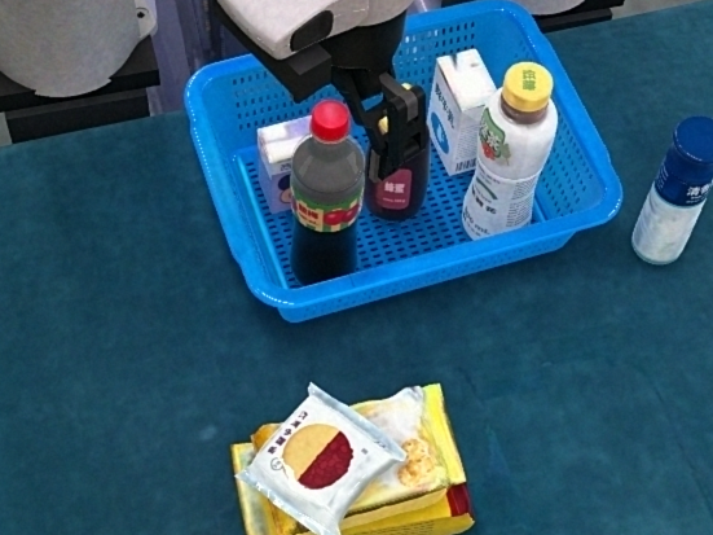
Estimate the camera's range to the dark drink bottle at (330, 176).
Options: 112.3 cm | 187.2 cm
=> 112.3 cm
How far into the scene is the white snack pack at (313, 448), counting from the camera?
Options: 105.4 cm | 34.6 cm | 60.4 cm | 19.8 cm
=> 105.4 cm
Quick one: depth of the blue-capped bottle at (672, 206)?
Options: 176.2 cm | 87.0 cm | 123.8 cm | 61.1 cm
=> 123.8 cm
Verify: the surface at (273, 494) has smaller depth from the camera than the white drink bottle at (493, 185).
Options: No | Yes
=> Yes
